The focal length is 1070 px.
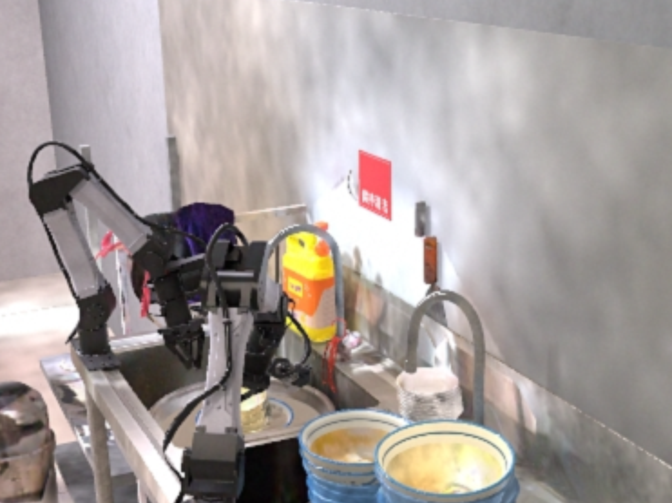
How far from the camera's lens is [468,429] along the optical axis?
1630 mm

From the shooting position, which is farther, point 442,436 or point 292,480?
point 292,480

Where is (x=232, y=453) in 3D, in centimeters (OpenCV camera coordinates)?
(-14.9, 29.1, 152.5)

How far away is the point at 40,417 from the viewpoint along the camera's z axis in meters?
3.219

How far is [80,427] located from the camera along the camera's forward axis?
2.941m

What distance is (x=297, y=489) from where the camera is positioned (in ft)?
6.291

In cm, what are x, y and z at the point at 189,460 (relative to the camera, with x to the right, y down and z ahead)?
(-21.4, 30.6, 154.2)

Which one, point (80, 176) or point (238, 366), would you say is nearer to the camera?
point (238, 366)

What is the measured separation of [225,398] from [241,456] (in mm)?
88

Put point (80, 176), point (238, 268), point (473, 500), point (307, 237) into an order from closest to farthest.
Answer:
point (473, 500)
point (238, 268)
point (80, 176)
point (307, 237)

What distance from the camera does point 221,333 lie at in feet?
5.235

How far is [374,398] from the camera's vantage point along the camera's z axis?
2.050 metres

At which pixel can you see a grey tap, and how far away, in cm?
[460, 303], 169.5 cm

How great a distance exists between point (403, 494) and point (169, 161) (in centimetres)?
213.0

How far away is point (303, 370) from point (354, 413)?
0.158 m

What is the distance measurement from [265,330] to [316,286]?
0.376 meters

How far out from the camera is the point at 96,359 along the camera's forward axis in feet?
7.283

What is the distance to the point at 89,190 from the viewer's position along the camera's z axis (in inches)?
83.74
